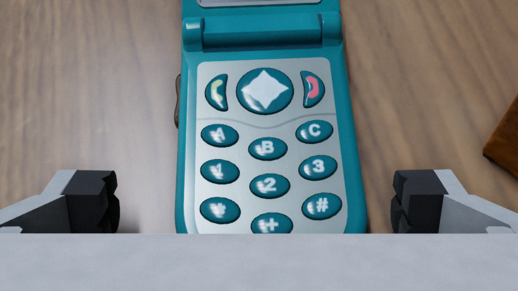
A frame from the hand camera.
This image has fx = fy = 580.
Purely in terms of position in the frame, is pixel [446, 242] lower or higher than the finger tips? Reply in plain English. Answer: Pixel [446, 242] is lower in the frame.
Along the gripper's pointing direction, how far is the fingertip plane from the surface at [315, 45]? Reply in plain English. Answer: The remaining forward travel before the fingers are even with the surface at [315, 45] is 3.5 centimetres.
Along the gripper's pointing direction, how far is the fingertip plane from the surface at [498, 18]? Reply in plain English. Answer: The remaining forward travel before the fingers are even with the surface at [498, 18] is 6.6 centimetres.
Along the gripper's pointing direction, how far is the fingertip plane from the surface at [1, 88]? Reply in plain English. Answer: The remaining forward travel before the fingers are even with the surface at [1, 88] is 4.5 centimetres.
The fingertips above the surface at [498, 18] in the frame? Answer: No.
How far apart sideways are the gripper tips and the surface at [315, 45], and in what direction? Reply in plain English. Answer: I need to move sideways to line up with the surface at [315, 45], and the move is 1.9 centimetres to the right.
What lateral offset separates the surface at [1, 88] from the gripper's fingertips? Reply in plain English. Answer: To line the gripper up with the surface at [1, 88], it needs to move 8.7 centimetres to the left.
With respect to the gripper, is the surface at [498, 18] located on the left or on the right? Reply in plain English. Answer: Compared with the jaws, the surface at [498, 18] is off to the right.
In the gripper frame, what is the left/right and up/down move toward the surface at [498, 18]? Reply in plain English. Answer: To line the gripper up with the surface at [498, 18] in its own frame, it should move 8.8 centimetres to the right and 3.5 centimetres up.
